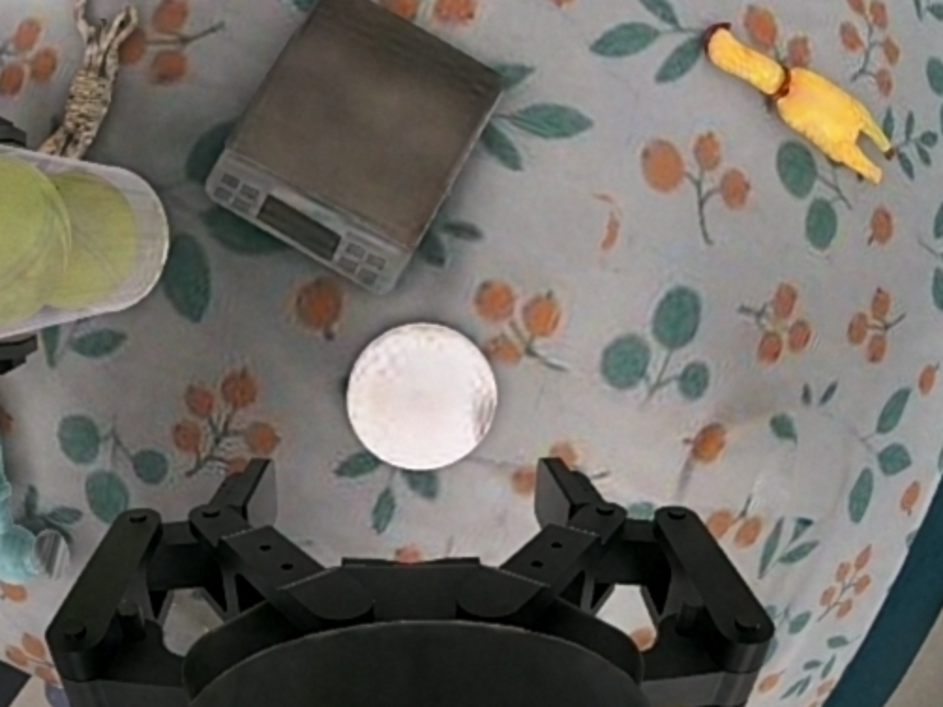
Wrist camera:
Prompt: What's the distance from my viewpoint to the white round lid?
Response: Roughly 11.5 in

Prompt: The kitchen scale width?
Response: Roughly 4.1 in

Prompt: What's the depth to the clear tube?
Response: Roughly 6.7 in

Prompt: What would you say the width of the white round lid is?
Response: Roughly 3.0 in

